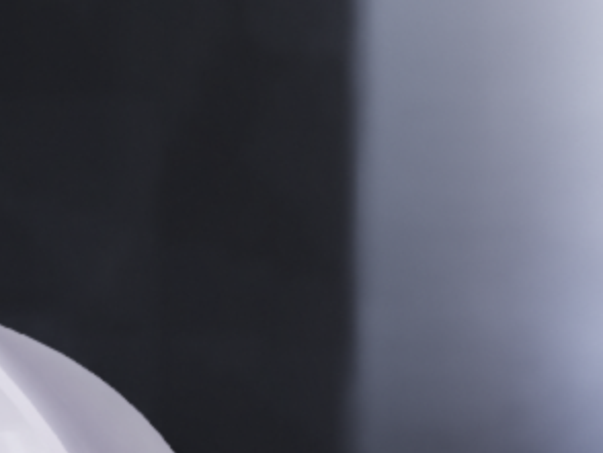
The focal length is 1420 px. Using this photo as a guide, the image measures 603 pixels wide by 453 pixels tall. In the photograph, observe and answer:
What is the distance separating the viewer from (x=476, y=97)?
28.2 cm

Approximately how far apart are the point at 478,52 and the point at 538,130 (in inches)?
0.77

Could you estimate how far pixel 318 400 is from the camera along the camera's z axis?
0.302 m

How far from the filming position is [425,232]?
289 millimetres

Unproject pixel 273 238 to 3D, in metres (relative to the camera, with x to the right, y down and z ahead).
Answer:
(-0.006, 0.003, 0.304)

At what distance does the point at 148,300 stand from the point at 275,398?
0.038m

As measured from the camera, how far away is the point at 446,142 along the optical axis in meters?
0.286

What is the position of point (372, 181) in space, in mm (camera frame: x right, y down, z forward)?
(14, -9, 293)

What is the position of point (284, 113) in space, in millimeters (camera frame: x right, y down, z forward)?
(-4, -24, 302)

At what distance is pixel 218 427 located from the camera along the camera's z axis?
0.313 meters

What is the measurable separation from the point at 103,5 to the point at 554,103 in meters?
0.107

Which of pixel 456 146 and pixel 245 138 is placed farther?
pixel 245 138

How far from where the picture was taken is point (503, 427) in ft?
0.930

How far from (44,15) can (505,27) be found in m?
0.111

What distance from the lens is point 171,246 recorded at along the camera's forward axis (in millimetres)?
316

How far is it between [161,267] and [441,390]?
0.071 metres

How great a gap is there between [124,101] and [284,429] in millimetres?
82

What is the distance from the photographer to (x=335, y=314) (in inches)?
11.77

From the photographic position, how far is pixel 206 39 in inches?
12.17
